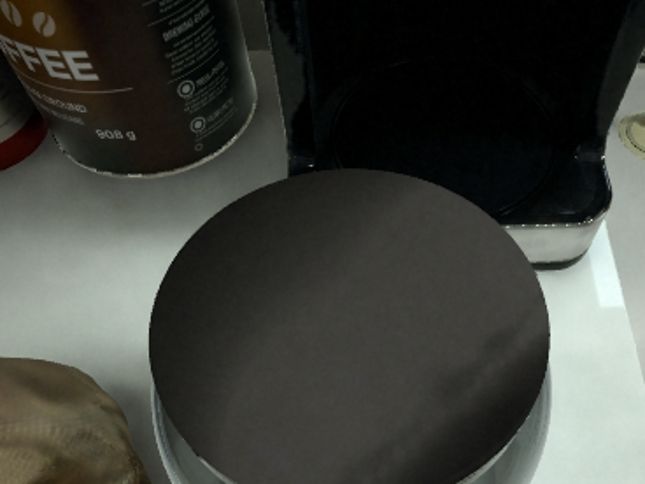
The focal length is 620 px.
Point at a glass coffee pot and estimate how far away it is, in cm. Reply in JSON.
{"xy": [351, 448], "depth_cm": 16.5}
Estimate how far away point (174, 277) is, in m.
0.193
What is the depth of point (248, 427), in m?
0.167
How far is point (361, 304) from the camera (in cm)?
18.7
